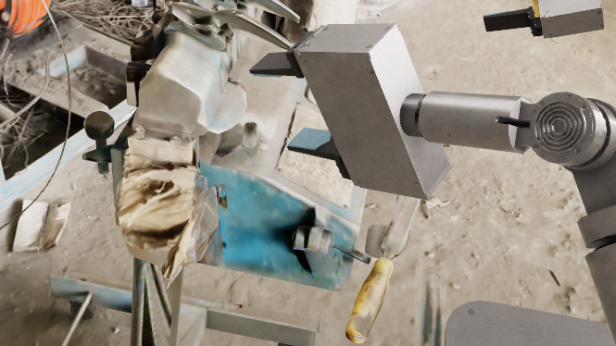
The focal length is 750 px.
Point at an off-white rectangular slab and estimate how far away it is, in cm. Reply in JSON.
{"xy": [31, 240], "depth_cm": 180.7}
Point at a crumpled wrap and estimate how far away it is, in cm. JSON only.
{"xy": [156, 189], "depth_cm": 77.7}
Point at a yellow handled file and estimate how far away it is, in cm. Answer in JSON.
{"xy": [377, 282], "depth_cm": 83.2}
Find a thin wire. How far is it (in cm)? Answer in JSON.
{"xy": [38, 96], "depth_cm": 79.7}
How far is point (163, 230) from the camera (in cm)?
78.0
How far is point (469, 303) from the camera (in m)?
1.283
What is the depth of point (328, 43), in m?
0.618
